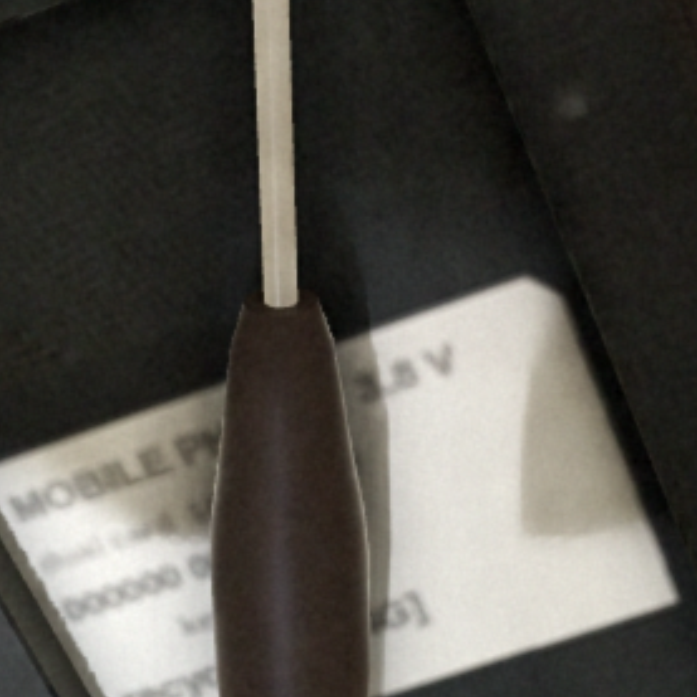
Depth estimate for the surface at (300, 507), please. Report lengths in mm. roughly 113 mm
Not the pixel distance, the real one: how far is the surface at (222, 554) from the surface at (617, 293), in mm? roughly 29 mm
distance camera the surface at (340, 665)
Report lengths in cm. roughly 11.8 cm
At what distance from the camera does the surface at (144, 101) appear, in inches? roughly 4.5 in
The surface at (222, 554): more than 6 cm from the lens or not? yep
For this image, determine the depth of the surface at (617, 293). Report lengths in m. roughly 0.114 m
